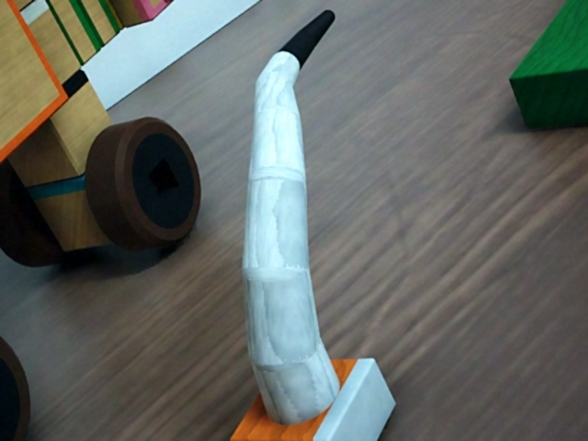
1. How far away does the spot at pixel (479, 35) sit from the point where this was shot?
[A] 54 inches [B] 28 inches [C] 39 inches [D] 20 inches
D
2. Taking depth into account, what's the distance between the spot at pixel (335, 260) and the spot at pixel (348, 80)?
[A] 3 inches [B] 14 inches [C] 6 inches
C
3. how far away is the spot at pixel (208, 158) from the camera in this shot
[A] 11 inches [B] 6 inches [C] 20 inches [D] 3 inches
C
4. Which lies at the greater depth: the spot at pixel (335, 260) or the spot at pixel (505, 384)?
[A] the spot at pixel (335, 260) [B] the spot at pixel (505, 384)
A
